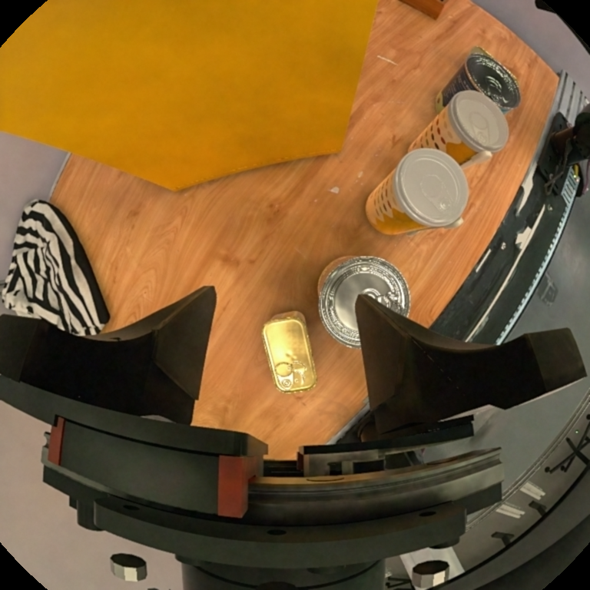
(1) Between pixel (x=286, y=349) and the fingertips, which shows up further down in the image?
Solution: Pixel (x=286, y=349)
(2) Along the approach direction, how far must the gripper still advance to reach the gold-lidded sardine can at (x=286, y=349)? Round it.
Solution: Roughly 4 centimeters
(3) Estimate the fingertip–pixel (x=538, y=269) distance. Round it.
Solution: Roughly 45 centimeters
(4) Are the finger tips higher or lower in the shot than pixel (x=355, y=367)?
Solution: Higher
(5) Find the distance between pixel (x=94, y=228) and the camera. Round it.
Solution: Roughly 36 centimeters
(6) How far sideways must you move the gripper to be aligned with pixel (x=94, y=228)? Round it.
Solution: 34 centimeters left
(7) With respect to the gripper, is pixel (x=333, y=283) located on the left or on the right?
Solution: Right
